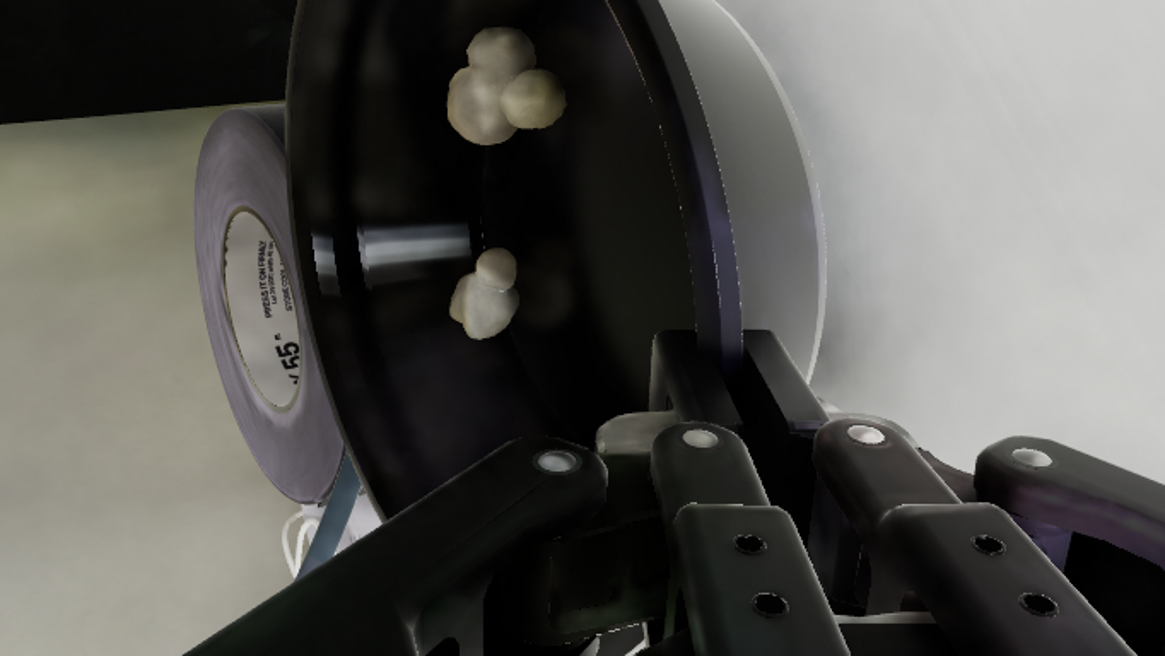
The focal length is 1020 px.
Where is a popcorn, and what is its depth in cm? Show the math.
Position in the image: (509, 76)
Edges: (452, 124), (536, 62)
Size in pixels = sqrt((536 - 452)^2 + (124 - 62)^2) = 104 px
True size ≈ 2.7 cm
Depth = focal length * true size / size in pixels = 1020 * 2.7 / 104 = 26.5 cm
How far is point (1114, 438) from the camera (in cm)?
18.0
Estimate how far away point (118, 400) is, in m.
0.90
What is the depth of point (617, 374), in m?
0.27
